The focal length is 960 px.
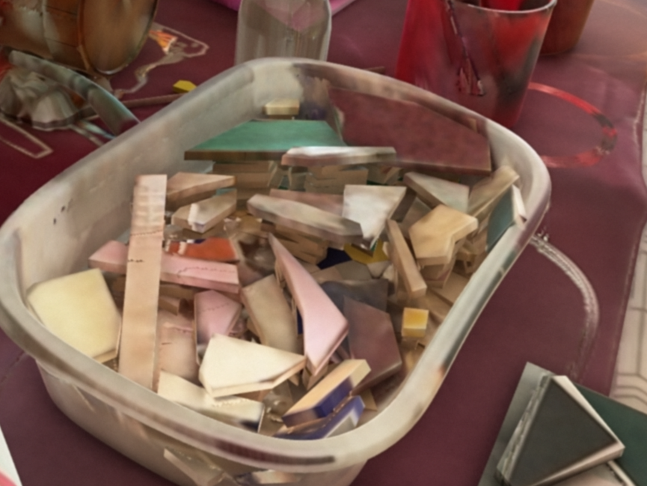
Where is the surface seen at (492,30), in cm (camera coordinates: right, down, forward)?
(10.5, -13.1, 59.2)

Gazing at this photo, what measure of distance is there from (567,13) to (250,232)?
0.376 m

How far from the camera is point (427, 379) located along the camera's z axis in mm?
370

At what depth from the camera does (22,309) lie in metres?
0.370

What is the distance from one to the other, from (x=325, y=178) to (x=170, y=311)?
12.5 centimetres

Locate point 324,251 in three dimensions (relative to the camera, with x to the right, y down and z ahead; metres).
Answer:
(0.000, 0.004, 0.482)

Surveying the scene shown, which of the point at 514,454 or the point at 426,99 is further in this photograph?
the point at 426,99

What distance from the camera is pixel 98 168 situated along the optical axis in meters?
0.455

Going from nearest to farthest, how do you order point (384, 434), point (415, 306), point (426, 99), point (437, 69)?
point (384, 434) < point (415, 306) < point (426, 99) < point (437, 69)

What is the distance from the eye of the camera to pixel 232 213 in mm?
508

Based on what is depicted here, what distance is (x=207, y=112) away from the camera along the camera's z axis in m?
0.526

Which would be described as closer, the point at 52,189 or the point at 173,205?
the point at 52,189

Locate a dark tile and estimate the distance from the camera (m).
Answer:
(550, 454), 0.405 m

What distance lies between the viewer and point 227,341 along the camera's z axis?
39.5cm

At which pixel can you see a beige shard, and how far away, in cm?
[322, 228], 46.7 cm

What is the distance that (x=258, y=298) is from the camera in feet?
1.423

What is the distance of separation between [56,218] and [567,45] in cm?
48.2

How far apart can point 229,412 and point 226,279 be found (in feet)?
0.249

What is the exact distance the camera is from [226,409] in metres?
0.374
